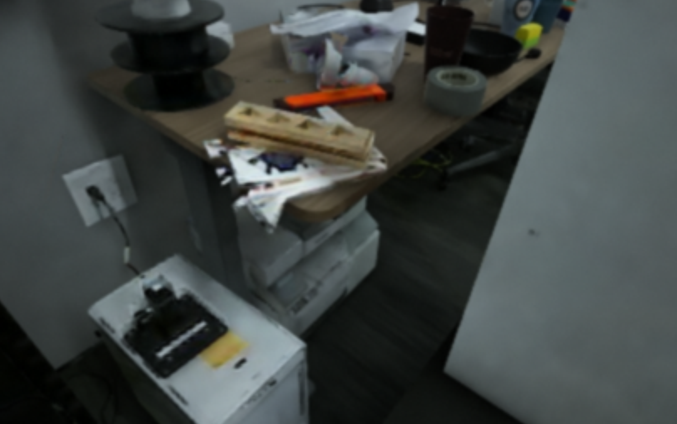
Q: How much distance separates the camera from the filament spool near (195, 47)? In centimetres, please.
A: Maybe 73.4 cm.
Q: Find the distance between point (431, 62) and the tan block near (289, 139). In centimetres, please.
A: Straight line: 37.1 cm.
Q: Find the distance between point (67, 409) and the camera. In centimetres, please.
A: Depth: 90.1 cm.
Q: At what distance from the camera does point (625, 307) appear? In centimetres, please.
A: Roughly 39.6 cm.
Q: Range to the tan block near (289, 139)? In centimetres, please.
A: I'd say 62.9 cm.
Q: Nearer to camera: point (587, 37), or point (431, 62)?
A: Point (587, 37).
